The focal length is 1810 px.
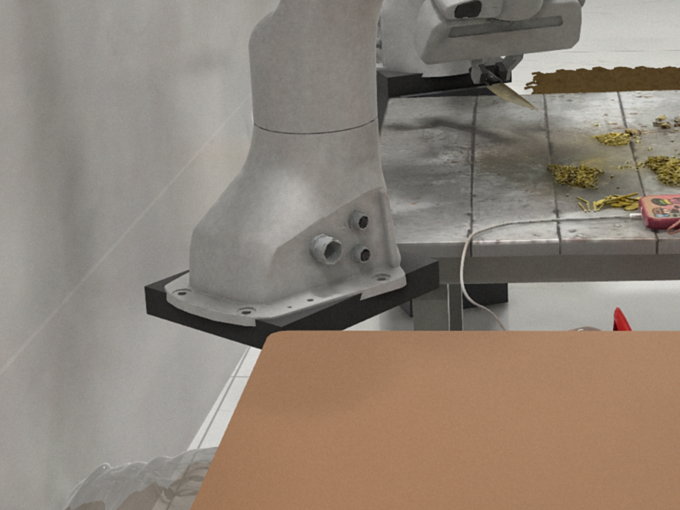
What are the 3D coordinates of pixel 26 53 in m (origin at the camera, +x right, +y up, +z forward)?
(-0.265, 0.170, 1.529)

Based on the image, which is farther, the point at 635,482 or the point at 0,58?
the point at 0,58

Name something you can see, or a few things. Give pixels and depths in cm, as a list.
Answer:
- kitchen knife (508,95): 212.6 cm
- white charging cable (633,215): 178.6 cm

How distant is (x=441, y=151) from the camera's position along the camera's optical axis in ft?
6.750

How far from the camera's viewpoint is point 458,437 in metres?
1.243

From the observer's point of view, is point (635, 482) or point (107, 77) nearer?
point (635, 482)

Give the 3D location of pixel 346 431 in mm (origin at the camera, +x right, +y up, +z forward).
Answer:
(5, -123, 1261)

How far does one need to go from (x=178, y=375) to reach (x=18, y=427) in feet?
1.644

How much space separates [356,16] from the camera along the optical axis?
1518 millimetres

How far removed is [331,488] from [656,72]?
253.2 cm

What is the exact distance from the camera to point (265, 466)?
1214mm

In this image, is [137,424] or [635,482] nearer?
[635,482]

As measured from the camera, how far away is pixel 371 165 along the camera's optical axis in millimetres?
1583

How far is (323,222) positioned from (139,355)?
1.296 feet

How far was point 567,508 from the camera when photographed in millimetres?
1135

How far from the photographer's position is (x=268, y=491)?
1.179 metres

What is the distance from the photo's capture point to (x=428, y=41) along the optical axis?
6.873 ft

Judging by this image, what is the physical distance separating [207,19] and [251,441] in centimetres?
96.4
